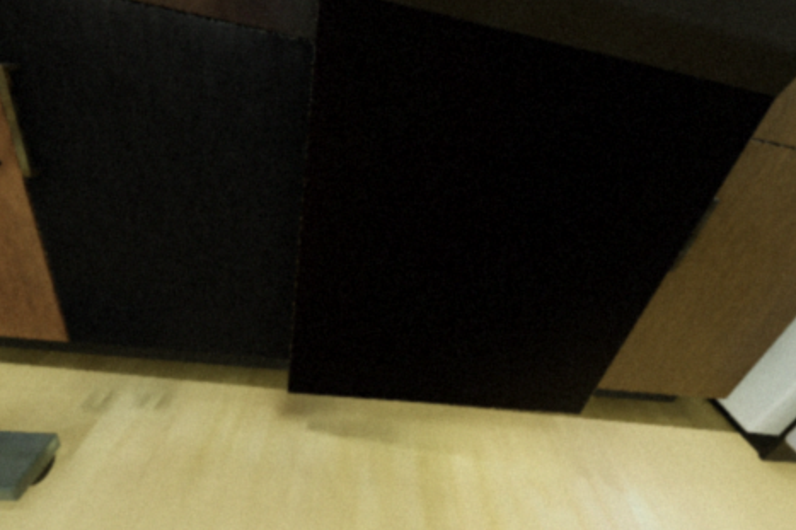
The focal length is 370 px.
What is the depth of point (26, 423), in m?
0.633
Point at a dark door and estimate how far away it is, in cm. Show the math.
Position in the image: (501, 106)
Edges: (310, 112), (748, 144)
Size in pixels = √((748 − 310)² + (144 − 112)²) = 439 px
Real size ≈ 60.0 cm
Distance = focal length × real size ÷ size in pixels = 370 × 60.0 ÷ 439 = 50.6 cm
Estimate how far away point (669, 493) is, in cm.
75.8
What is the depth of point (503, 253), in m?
0.576
